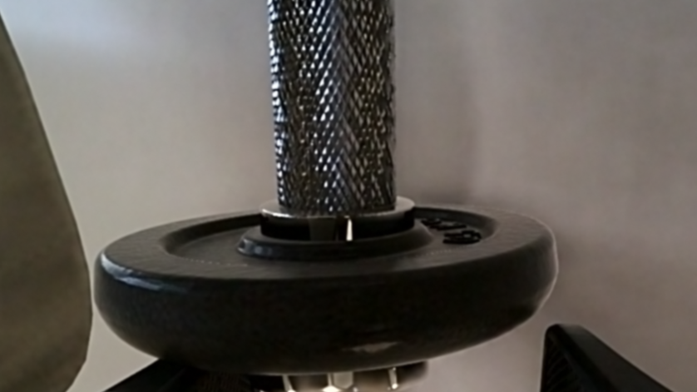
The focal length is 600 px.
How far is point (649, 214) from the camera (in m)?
0.149
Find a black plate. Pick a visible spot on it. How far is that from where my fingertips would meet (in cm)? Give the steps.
Where the fingertips would meet: pixel (398, 372), depth: about 12.0 cm
Black plate: pixel (244, 313), depth: about 8.5 cm
Ahead = object depth - fingertip depth = 8.5 - 12.0 = -3.5 cm
Right of the fingertips: about -2.0 cm
Down from the fingertips: about -1.6 cm
Distance = sqrt(ahead^2 + right^2 + down^2) = sqrt((-3.5)^2 + (-2.0)^2 + (-1.6)^2) = 4.3 cm
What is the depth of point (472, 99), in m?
0.160
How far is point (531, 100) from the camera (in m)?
0.155
